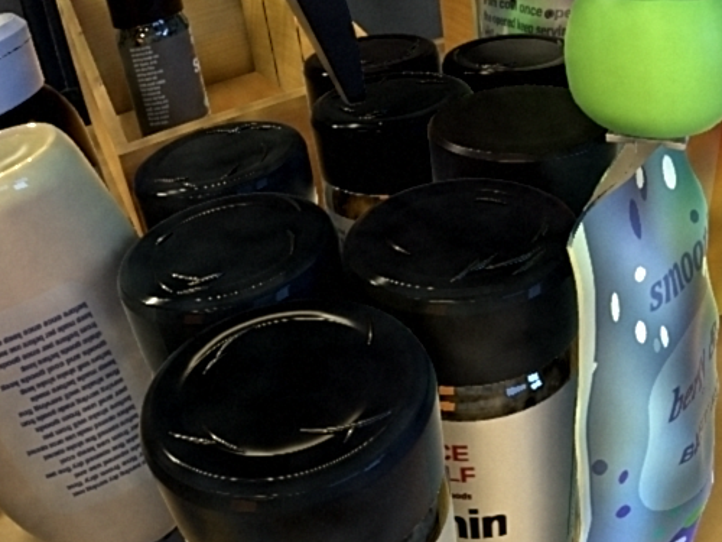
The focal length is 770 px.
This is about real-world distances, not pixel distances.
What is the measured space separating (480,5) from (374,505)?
219 millimetres

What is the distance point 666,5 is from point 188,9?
0.512m

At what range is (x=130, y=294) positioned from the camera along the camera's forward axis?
0.137 m

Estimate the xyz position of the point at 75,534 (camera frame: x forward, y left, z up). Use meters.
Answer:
(0.173, 0.071, -0.064)

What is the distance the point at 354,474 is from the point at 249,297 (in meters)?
0.046

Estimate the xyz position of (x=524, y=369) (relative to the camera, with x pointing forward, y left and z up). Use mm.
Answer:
(128, -28, -17)

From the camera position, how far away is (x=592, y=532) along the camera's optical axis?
150mm

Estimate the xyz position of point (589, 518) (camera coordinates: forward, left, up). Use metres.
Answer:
(0.144, -0.046, -0.050)

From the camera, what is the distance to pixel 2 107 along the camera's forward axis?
19.9 centimetres

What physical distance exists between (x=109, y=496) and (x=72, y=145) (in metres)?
0.082

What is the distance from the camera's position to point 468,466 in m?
0.139

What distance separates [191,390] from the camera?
111 millimetres

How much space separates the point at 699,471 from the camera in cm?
15.2

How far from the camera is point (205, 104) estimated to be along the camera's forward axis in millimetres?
447

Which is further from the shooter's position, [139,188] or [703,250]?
[139,188]

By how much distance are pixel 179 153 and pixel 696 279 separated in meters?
0.127

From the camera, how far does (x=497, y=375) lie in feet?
0.418

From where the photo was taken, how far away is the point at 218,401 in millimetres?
108

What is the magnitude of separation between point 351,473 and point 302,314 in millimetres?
36
